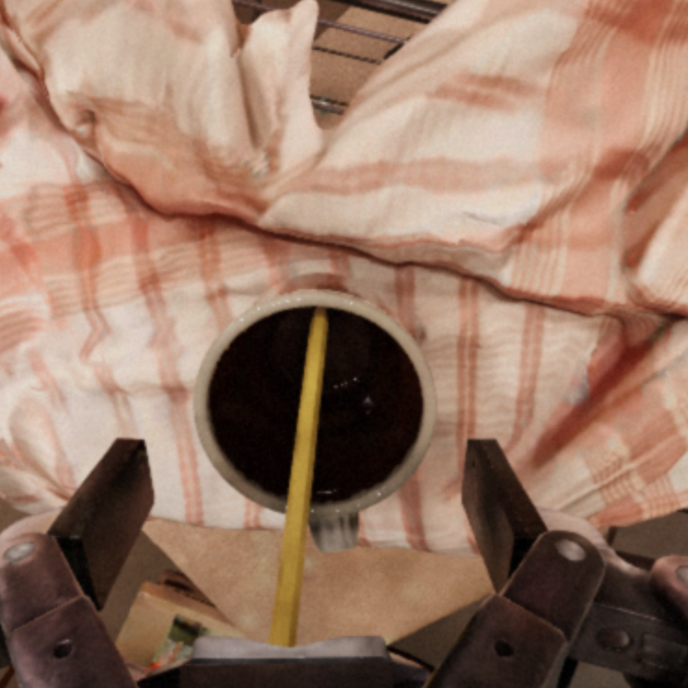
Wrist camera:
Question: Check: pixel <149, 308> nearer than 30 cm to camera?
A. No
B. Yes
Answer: B. Yes

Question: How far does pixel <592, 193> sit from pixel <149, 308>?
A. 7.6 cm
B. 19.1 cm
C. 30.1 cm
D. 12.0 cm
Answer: B. 19.1 cm

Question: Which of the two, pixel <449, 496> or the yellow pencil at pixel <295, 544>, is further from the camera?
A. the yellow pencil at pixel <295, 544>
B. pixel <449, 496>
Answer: B. pixel <449, 496>

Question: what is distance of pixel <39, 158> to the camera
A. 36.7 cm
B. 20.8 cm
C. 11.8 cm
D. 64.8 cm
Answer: B. 20.8 cm

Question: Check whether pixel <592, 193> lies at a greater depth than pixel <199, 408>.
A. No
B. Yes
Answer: B. Yes

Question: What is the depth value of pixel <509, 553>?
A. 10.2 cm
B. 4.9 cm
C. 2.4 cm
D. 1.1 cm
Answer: A. 10.2 cm

